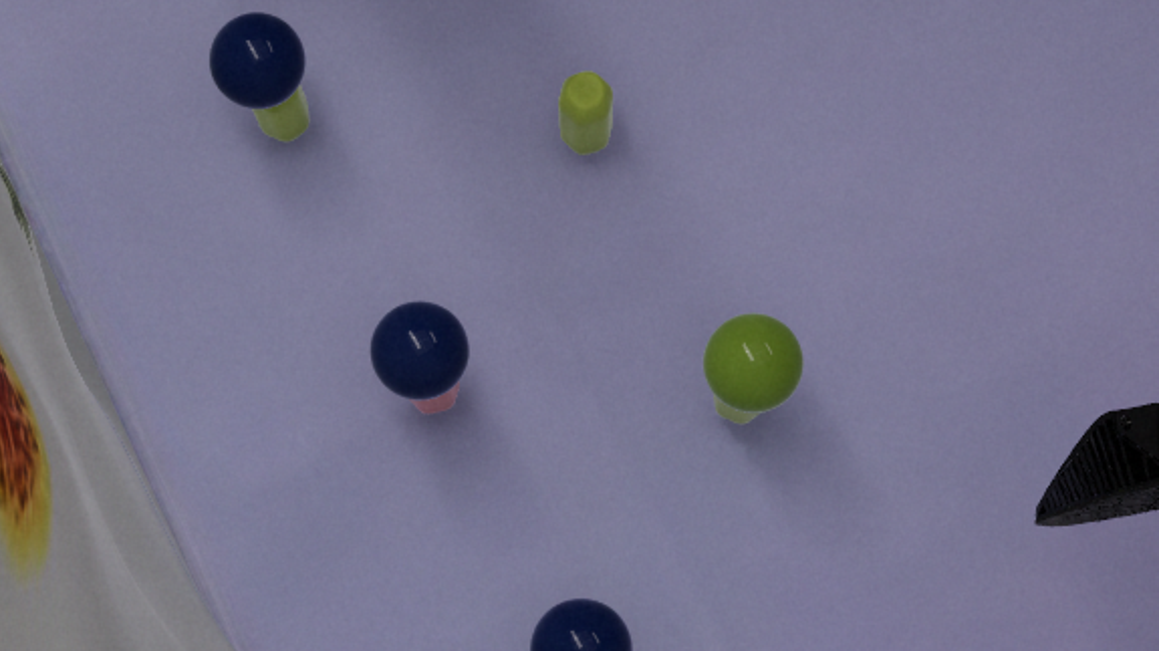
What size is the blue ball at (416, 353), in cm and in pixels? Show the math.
Actual size ~ 3.4 cm
Edge pixels: (385, 385), (455, 315)
Apparent size = sqrt((455 - 385)**2 + (385 - 315)**2) = 99 px
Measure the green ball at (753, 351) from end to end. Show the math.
Actual size ~ 3.5 cm
Edge pixels: (753, 312), (753, 412)
Apparent size = 412 - 312 = 100 px
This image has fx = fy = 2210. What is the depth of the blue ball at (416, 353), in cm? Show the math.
Depth = focal length * actual size / apparent size = 2210 * 3.4 / 99 = 75.9 cm
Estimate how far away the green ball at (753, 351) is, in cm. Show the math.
Depth = focal length * actual size / apparent size = 2210 * 3.5 / 100 = 77.3 cm
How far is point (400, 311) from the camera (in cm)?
76.4
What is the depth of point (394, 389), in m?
0.766
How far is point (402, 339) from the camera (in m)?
0.756
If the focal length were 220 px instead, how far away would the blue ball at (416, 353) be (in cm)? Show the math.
Depth = focal length * actual size / apparent size = 220 * 3.4 / 99 = 7.6 cm
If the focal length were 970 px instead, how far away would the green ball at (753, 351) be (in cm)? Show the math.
Depth = focal length * actual size / apparent size = 970 * 3.5 / 100 = 34.0 cm
